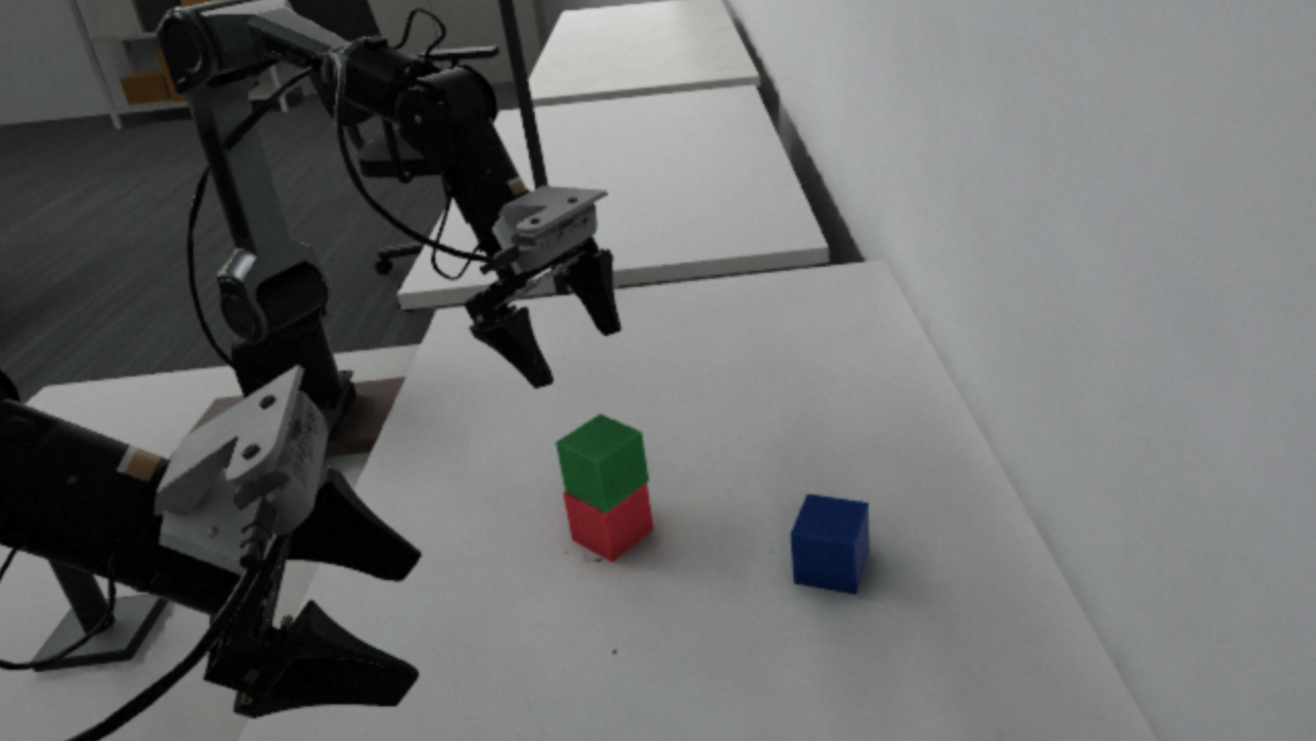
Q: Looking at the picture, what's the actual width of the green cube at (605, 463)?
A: 78 mm
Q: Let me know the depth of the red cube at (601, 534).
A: 769 mm
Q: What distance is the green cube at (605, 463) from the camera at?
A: 741 mm
